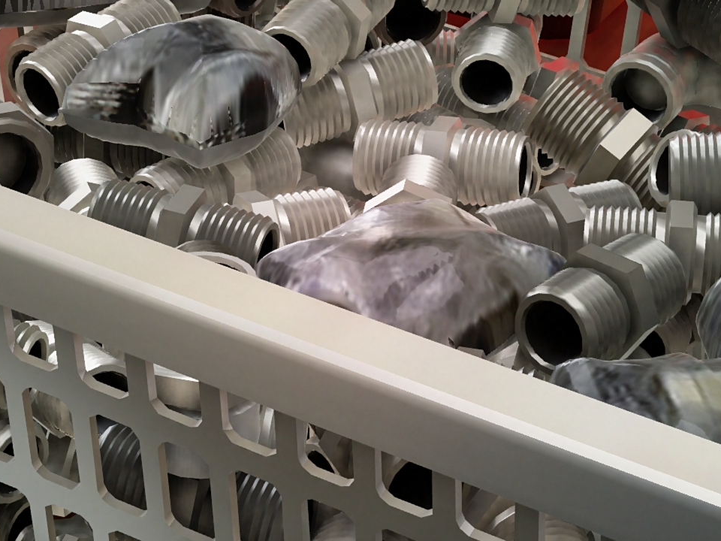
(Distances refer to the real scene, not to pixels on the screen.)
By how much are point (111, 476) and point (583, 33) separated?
266 mm

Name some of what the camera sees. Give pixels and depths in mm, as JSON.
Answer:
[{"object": "white basket", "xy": [515, 443], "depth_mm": 421}, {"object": "straight fitting", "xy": [595, 302], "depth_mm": 544}, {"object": "plastic-wrapped package", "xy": [179, 99], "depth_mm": 618}]

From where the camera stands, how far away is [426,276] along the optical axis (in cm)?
55.2

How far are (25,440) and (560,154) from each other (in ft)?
0.64

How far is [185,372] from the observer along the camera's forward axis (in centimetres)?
45.3

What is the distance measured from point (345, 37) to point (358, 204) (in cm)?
4.2

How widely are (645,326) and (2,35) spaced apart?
0.31 metres

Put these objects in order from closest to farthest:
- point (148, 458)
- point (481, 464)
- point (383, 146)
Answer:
point (481, 464) → point (148, 458) → point (383, 146)

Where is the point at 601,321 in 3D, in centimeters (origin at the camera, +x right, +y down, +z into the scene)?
(5.0, 1.0, 54.4)

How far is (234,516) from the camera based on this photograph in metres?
0.50

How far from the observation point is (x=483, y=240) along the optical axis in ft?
1.84

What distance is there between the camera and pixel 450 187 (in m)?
0.64

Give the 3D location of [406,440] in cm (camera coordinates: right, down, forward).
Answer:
(0.8, 2.8, 43.3)

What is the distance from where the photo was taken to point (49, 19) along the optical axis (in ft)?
2.21

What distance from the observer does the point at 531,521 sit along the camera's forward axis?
1.481 feet

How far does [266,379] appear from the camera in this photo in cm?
44.4

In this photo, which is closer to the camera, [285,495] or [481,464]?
[481,464]

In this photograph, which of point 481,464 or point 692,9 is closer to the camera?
point 481,464
